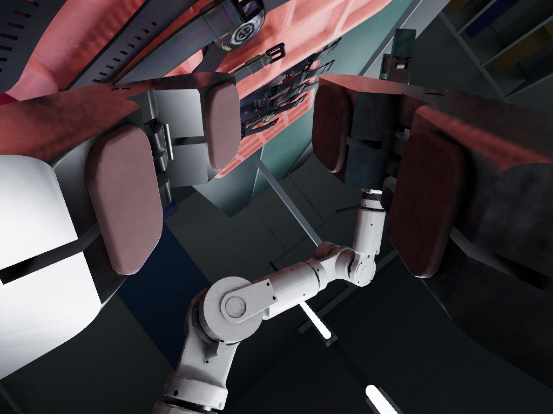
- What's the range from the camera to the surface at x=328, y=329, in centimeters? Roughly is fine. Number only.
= 109
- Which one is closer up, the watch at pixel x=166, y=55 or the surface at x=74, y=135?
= surface at x=74, y=135
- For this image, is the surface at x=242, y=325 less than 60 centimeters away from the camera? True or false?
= True
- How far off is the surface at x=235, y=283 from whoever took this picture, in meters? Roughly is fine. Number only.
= 0.43
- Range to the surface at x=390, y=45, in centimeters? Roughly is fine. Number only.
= 112
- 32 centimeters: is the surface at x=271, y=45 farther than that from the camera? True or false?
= False
